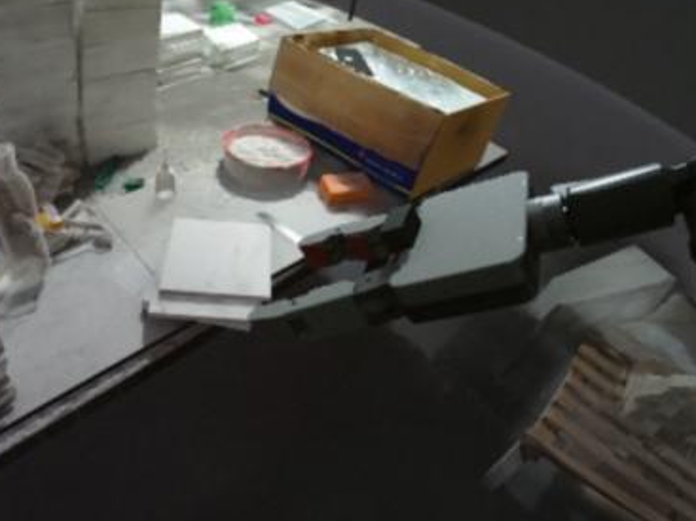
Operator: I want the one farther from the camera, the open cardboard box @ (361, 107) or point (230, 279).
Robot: The open cardboard box @ (361, 107)
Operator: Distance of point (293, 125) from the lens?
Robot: 107.3 centimetres
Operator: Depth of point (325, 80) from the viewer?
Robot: 94.6 centimetres
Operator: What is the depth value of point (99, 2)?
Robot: 68.6 centimetres
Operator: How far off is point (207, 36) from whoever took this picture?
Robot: 132.0 centimetres
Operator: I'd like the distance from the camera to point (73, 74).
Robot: 73.5 centimetres
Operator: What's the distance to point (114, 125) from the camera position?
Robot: 86.1 centimetres
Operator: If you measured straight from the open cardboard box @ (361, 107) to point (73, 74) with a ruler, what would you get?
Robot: 53.5 centimetres
